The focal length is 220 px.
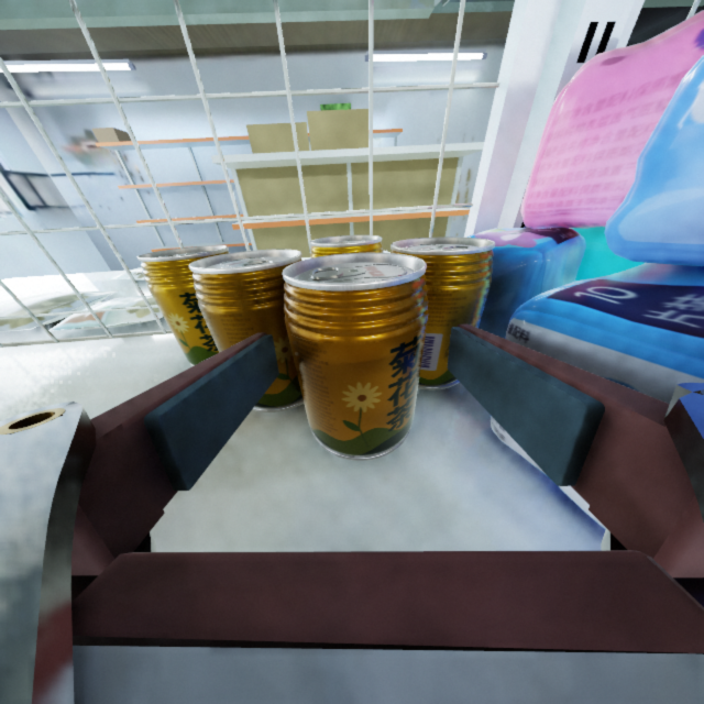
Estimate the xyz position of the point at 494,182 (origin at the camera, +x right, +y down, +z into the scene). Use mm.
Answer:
(126, -150, 194)

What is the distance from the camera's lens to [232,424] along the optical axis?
0.065 m

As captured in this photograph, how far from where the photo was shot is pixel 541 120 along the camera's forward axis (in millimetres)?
164

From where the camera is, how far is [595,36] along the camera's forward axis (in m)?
0.139

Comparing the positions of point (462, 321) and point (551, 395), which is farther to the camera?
point (462, 321)

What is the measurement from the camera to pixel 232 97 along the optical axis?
0.533 feet

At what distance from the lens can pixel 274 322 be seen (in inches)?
4.47

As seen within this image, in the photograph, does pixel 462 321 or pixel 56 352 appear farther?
pixel 56 352

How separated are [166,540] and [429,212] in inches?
79.35

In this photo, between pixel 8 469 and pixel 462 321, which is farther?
pixel 462 321

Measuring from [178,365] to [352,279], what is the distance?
7.79 inches

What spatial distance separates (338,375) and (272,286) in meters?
0.058

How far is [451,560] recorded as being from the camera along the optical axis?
0.018 meters

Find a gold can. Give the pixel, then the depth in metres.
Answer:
(348,349), 0.076 metres

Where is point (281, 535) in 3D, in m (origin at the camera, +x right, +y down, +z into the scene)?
(-0.029, 0.074, 0.089)

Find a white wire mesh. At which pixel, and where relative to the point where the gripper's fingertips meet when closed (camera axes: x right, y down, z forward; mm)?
(97, 57), offset (-173, -190, 35)

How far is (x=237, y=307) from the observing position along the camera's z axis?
10.6cm

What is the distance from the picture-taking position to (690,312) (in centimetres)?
6.1

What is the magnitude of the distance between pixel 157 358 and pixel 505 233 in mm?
320
